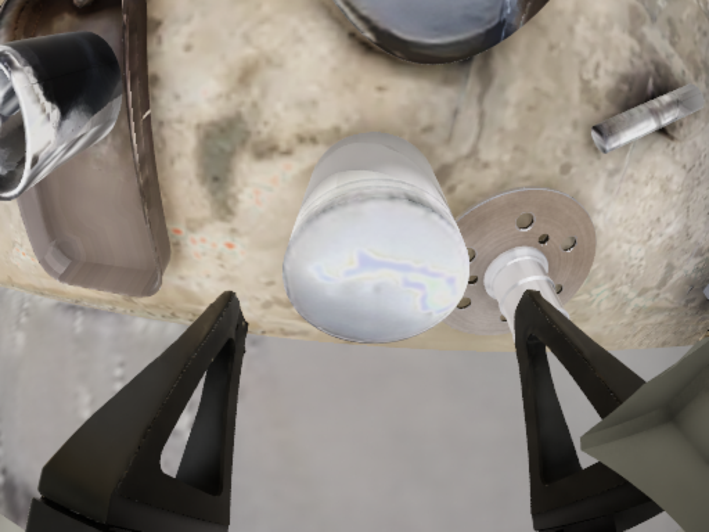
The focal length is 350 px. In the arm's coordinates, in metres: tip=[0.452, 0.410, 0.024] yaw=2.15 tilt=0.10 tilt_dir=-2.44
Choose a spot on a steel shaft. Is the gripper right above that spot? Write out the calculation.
Steel shaft: pixel (636, 126)
Where the gripper would land: (376, 202)
Gap right in the image: about 0.117 m
Gap up in the image: about 0.055 m
Image right, in the arm's axes = (cos(yaw), sin(yaw)) = (cos(2.15), sin(2.15)) = (-0.547, 0.837)
Image up, in the arm's axes = (-sin(yaw), cos(yaw)) = (-0.837, -0.547)
Move = gap right * image right + gap up * image up = 0.117 * (-0.547, 0.837) + 0.055 * (-0.837, -0.547) = (-0.110, 0.068) m
Target = tip + move = (0.452, 0.410) + (-0.110, 0.068) = (0.342, 0.478) m
Length of the move = sqrt((-0.110)^2 + 0.068^2) = 0.129 m
Lined up (within 0.02 m)? 0.129 >= 0.02, so no
